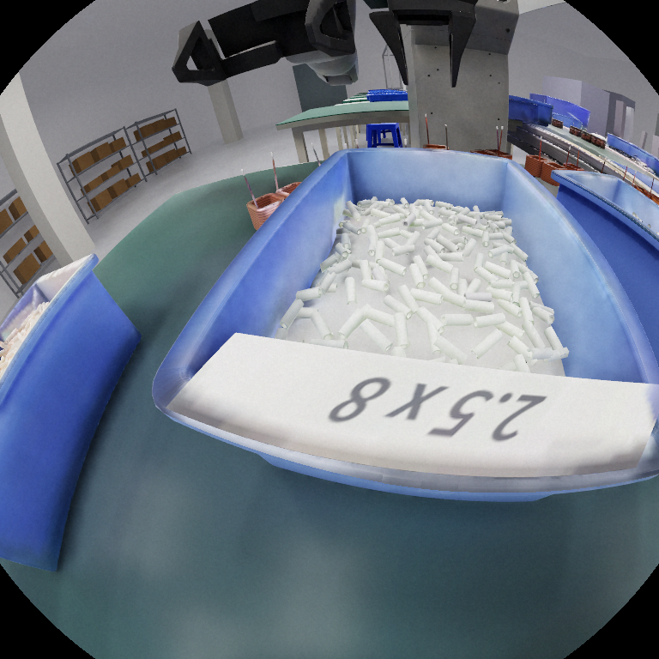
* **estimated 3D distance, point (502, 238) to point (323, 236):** 85 millimeters.
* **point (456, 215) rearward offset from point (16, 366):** 63 millimeters.
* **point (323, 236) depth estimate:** 118 millimeters.
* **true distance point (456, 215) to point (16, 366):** 218 millimeters.
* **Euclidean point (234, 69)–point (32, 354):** 260 millimeters.
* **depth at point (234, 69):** 159 millimeters.
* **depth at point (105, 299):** 118 millimeters.
